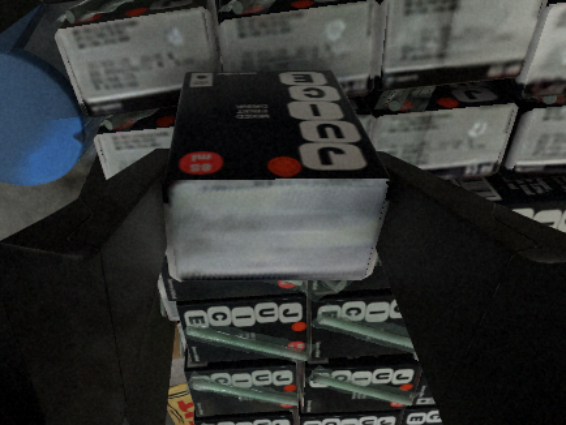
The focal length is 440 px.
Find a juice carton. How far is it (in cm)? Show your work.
Pixel: (309, 198)
Opposite edges: (168, 162), (391, 196)
Span in pixels = √((391 - 168)² + (196 - 162)²) = 226 px
Actual span ≈ 4.8 cm
Distance = focal length · actual span / span in pixels = 440 · 4.8 / 226 = 9.3 cm
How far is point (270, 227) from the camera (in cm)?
9.7
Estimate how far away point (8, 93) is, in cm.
89.2
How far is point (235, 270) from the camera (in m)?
0.105
